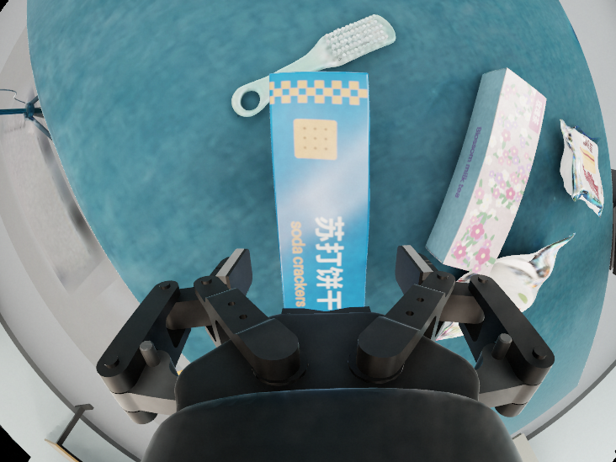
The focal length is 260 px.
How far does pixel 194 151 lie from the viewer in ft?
0.735

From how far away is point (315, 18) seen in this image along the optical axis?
0.182 metres

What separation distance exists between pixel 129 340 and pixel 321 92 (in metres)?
0.132

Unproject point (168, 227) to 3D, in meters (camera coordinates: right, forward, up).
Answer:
(-0.146, 0.249, 0.003)

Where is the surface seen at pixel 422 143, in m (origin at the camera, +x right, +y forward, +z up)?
(0.104, 0.215, 0.080)

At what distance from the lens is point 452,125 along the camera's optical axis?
0.207 metres

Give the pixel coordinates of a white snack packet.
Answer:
[573, 169]

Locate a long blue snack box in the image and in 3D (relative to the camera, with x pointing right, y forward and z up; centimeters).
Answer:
[337,204], at (1.5, 13.4, 1.3)

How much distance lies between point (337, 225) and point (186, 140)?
17.6 cm

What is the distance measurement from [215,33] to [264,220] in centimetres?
19.1

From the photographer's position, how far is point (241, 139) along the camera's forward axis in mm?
220

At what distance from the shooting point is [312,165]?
0.129m

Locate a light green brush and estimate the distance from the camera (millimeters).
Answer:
(358, 45), 184 millimeters

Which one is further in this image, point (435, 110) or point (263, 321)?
point (435, 110)

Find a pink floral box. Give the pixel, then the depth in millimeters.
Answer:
(472, 212), 191 millimeters

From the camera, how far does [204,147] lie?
223 millimetres

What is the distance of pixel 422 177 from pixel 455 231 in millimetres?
60

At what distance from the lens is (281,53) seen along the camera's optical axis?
0.194 meters

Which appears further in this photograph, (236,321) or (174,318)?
(174,318)

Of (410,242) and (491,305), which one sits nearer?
(491,305)

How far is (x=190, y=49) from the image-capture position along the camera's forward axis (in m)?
0.192
